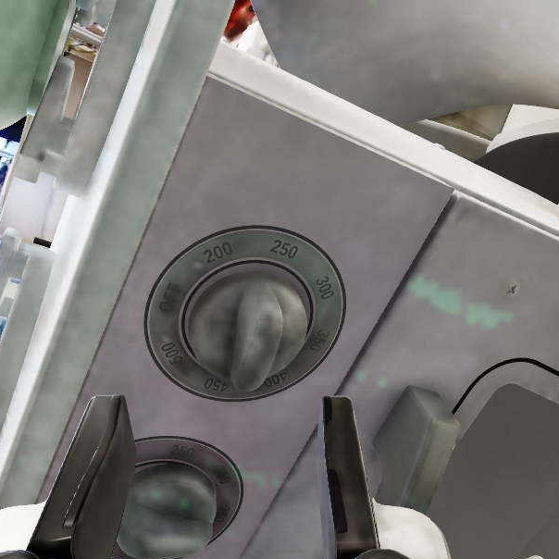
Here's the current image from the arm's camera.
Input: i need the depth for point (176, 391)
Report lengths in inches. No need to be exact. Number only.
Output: 7
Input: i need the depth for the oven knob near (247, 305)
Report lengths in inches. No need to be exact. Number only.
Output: 6
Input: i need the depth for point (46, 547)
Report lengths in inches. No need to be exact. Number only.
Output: 4
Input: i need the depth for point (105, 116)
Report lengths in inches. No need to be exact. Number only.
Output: 7
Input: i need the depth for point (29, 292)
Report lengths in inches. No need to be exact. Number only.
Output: 10
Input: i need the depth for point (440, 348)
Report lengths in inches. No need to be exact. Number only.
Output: 7
